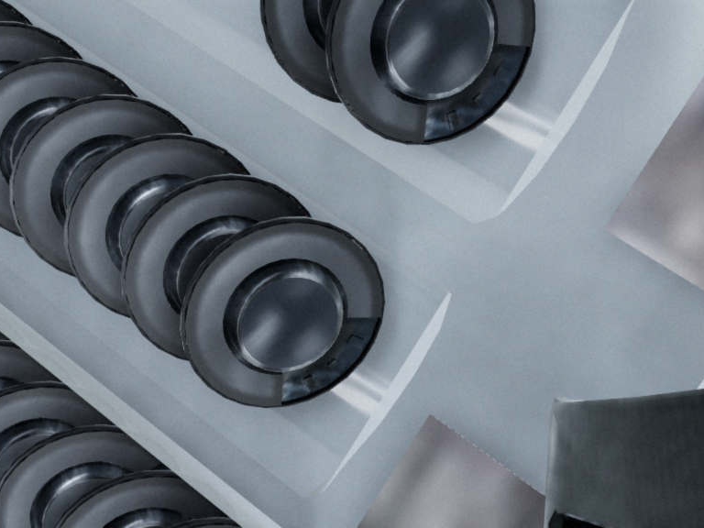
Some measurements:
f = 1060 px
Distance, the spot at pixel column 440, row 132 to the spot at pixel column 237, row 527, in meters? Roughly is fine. ~0.07 m
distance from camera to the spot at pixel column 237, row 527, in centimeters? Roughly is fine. ~16 cm
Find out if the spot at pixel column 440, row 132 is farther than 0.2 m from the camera No
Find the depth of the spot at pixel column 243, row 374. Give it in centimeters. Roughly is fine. ~16 cm
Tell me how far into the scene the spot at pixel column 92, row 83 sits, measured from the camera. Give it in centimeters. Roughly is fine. ~17 cm
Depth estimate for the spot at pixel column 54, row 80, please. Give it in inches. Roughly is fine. ~7 in
